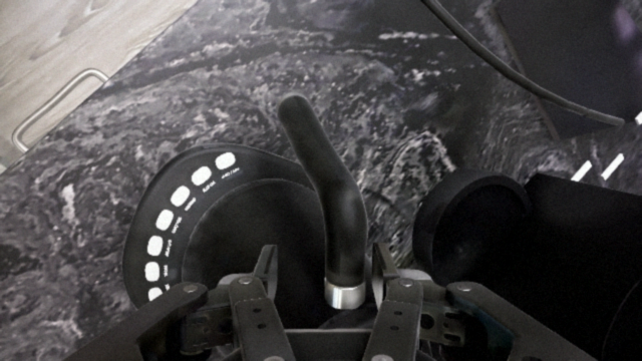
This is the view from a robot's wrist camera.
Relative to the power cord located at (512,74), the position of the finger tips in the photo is lower.
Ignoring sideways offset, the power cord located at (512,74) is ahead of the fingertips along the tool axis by 0.183 m.
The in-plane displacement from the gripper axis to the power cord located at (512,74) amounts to 0.160 m right and 0.095 m up.
